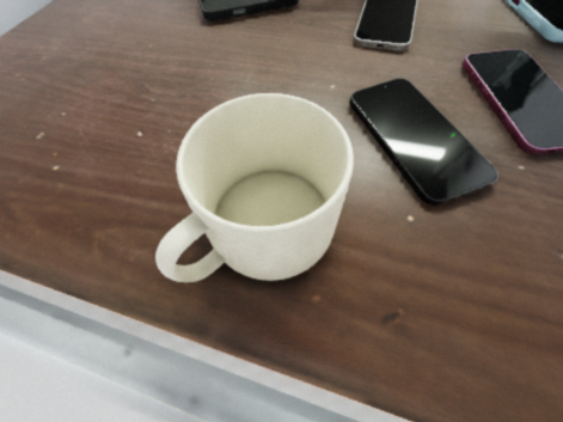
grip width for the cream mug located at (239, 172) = 8.2 centimeters
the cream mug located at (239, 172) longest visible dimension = 11.6 centimeters
